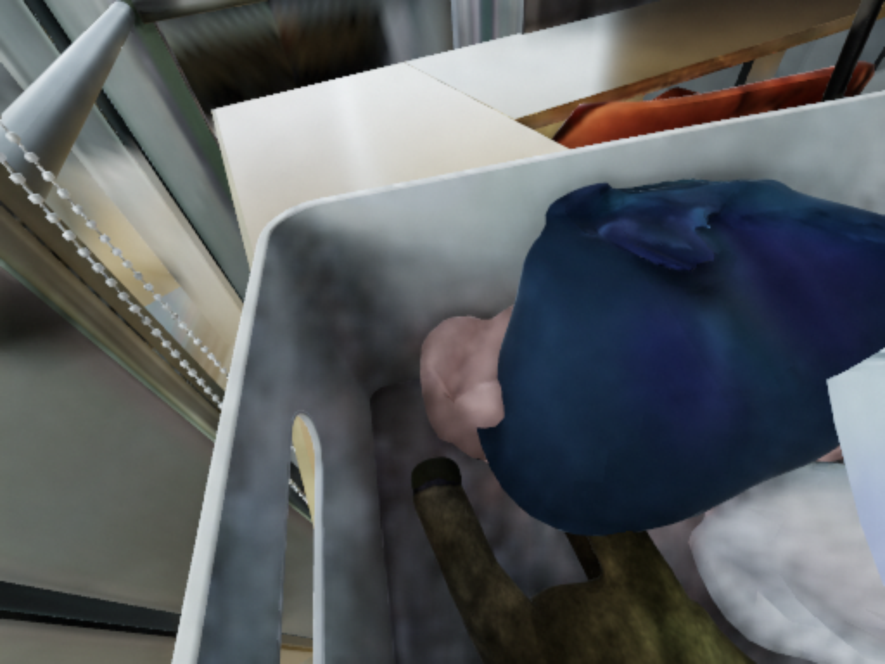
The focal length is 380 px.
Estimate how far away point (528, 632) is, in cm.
14.9
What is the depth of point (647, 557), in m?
0.162
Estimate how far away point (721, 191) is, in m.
0.196
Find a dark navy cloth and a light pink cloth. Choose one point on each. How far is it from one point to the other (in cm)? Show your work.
Dark navy cloth: at (707, 353), depth ~ 14.5 cm
Light pink cloth: at (465, 396), depth ~ 21.0 cm
Offset in the image plane ~ 9.2 cm
Depth offset = 21.0 - 14.5 = 6.5 cm
Total distance = sqrt(offset in the image plane**2 + depth offset**2) = sqrt(9.2**2 + 6.5**2) = 11.3 cm
